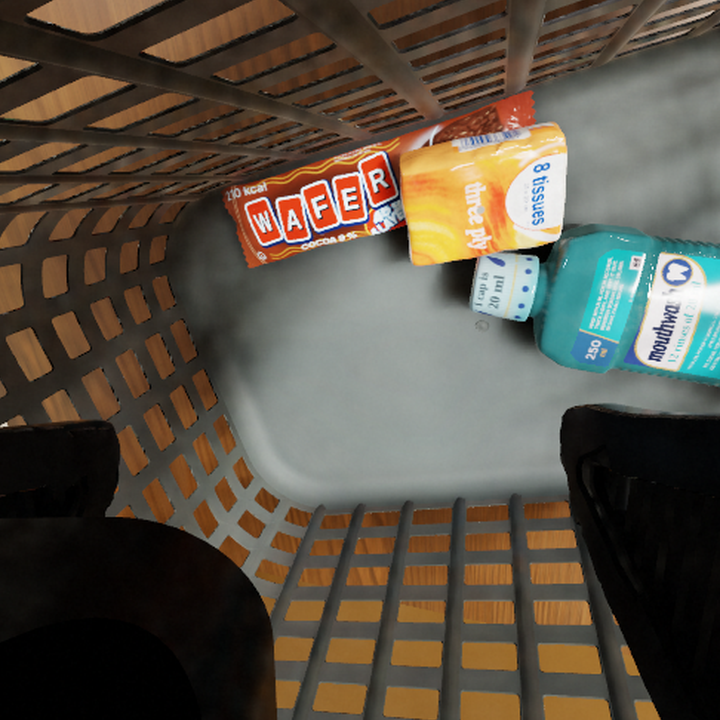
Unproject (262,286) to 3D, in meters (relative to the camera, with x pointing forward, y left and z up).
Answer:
(0.311, 0.062, 0.047)

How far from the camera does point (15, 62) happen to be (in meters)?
0.315

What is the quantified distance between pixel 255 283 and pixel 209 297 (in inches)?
1.40

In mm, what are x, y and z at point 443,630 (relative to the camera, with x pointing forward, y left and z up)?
(253, -43, -140)

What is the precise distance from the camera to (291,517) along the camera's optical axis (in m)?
0.433

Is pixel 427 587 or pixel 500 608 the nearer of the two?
pixel 427 587

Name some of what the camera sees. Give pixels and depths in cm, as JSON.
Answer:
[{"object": "blue green mouthwash bottle", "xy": [652, 292], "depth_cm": 22.1}, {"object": "grey plastic basket", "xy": [385, 402], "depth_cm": 32.6}, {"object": "orange tissue pack", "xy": [525, 175], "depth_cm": 21.3}]

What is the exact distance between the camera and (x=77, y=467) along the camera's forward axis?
0.285 feet

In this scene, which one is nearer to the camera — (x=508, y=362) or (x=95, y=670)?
(x=95, y=670)

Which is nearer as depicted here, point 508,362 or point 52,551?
point 52,551

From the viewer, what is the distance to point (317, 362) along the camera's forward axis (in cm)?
32.5

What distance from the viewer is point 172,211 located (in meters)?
0.333

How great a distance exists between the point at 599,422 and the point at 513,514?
0.802 feet

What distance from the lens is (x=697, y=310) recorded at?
21.9cm

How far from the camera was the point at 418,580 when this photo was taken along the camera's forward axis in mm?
428

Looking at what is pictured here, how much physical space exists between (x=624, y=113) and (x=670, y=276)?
8.0 cm

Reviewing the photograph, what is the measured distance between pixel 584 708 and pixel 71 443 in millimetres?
439

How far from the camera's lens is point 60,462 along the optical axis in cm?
8.2
